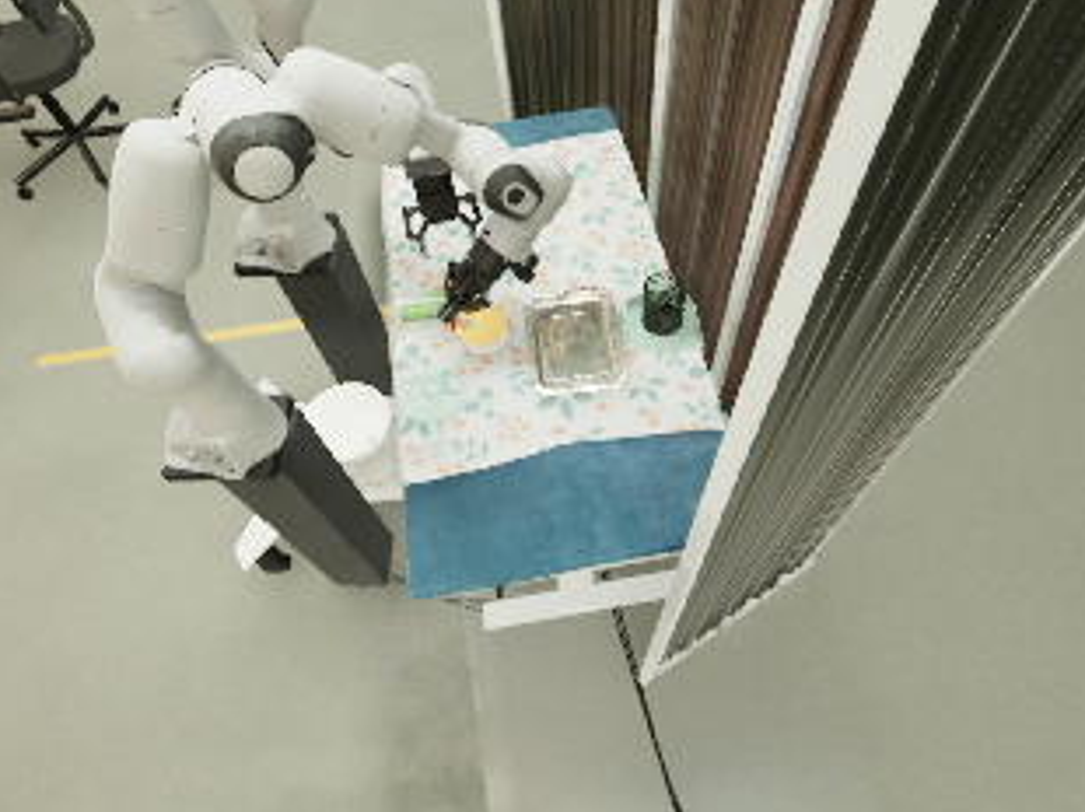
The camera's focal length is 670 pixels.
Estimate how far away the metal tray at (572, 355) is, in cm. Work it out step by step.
True size: about 18.8 cm
Edges: (528, 346), (622, 334)
Apparent size = sqrt((622 - 528)^2 + (346 - 334)^2) = 95 px
Distance from the camera = focal length * true size / apparent size = 670 * 18.8 / 95 = 132.6 cm
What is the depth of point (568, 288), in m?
1.413
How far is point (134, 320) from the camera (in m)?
0.895
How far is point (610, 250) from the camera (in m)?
1.464
